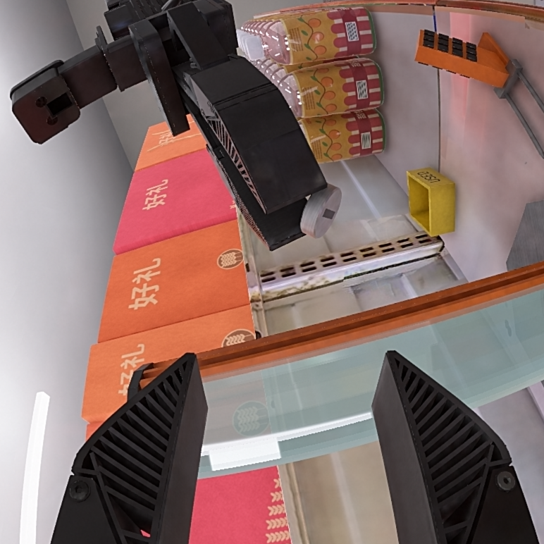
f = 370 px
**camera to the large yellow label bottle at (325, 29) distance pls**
Roughly 412mm.

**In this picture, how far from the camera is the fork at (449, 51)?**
Roughly 215mm.

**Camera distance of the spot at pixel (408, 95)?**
Roughly 403mm.

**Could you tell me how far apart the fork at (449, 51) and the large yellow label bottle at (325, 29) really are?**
Roughly 259mm.

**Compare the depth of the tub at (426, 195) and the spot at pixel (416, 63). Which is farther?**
The tub at (426, 195).

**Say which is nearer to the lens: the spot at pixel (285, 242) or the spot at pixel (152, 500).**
The spot at pixel (152, 500).

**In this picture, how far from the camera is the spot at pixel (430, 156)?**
Roughly 401mm.

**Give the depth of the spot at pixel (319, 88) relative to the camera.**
Roughly 458mm.

